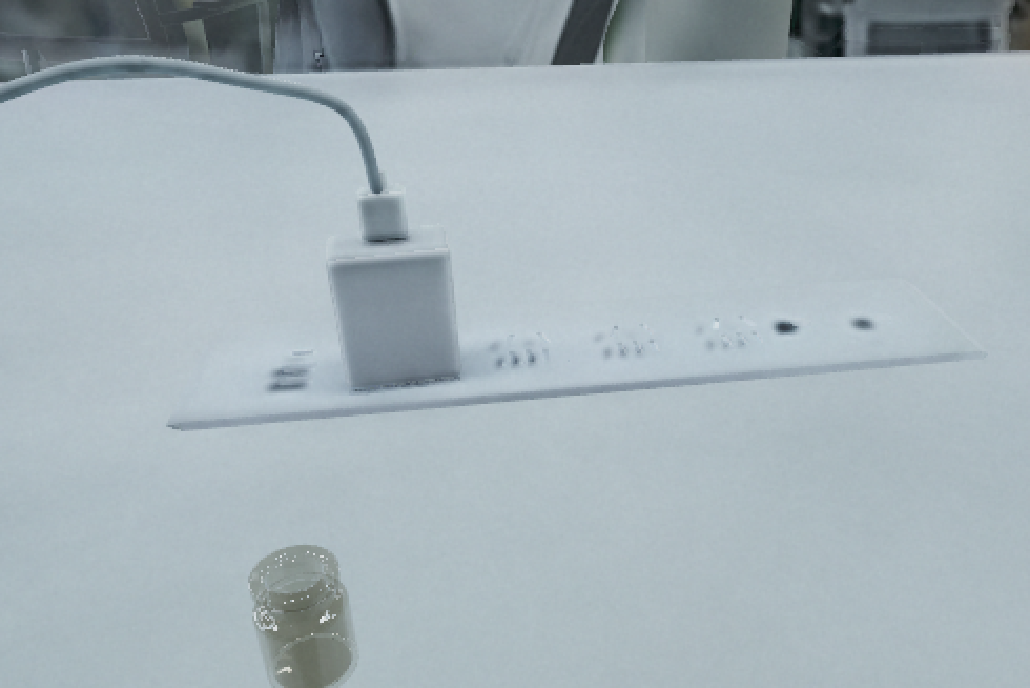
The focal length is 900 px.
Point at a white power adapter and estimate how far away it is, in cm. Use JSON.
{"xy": [421, 344], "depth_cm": 31.7}
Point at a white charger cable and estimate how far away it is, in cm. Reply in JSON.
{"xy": [392, 213], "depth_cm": 30.0}
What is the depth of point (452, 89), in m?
0.766
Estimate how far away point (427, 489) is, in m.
0.276
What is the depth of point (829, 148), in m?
0.612
